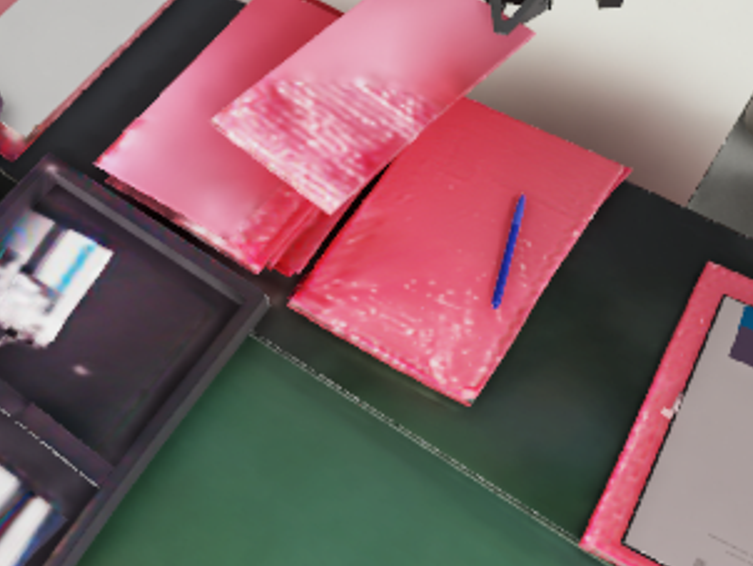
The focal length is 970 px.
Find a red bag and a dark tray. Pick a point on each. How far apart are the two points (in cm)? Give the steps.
Red bag: at (440, 295), depth ~ 90.0 cm
Dark tray: at (128, 335), depth ~ 91.5 cm
Offset across the image ~ 29.4 cm
Depth offset = 91.5 - 90.0 = 1.5 cm
Distance = sqrt(offset across the image**2 + depth offset**2) = sqrt(29.4**2 + 1.5**2) = 29.4 cm
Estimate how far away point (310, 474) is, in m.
0.840
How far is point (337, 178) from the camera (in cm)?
89.0
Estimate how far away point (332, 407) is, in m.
0.871
